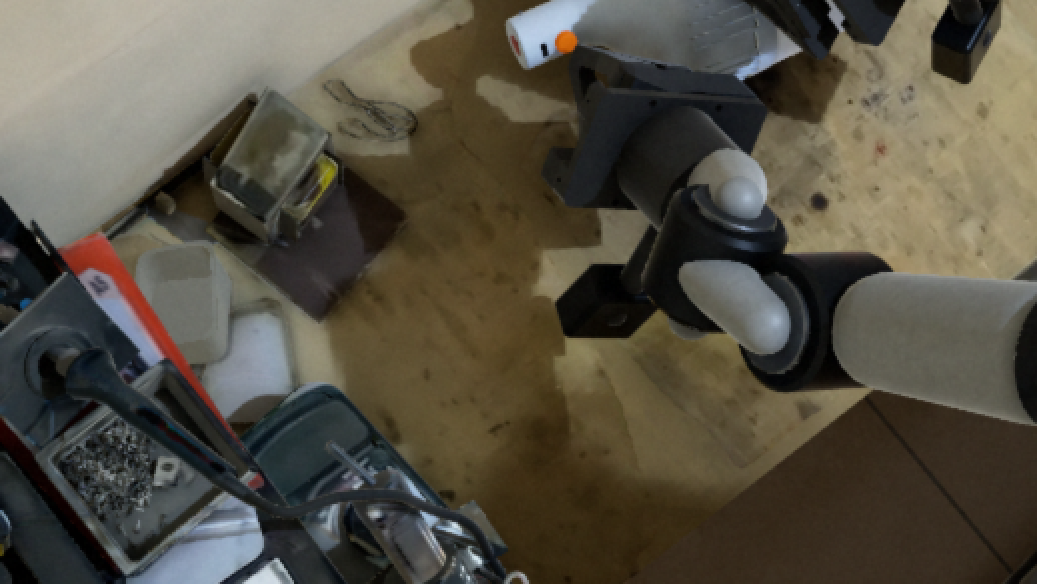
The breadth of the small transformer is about 0.06 m.
